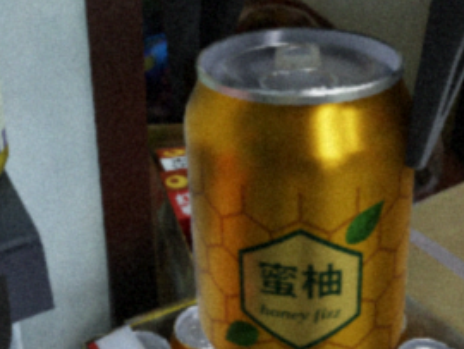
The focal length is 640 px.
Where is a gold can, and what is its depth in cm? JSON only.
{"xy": [310, 153], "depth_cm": 15.2}
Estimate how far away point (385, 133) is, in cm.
15.7
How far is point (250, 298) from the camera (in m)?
0.171
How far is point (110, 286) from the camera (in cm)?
75.2
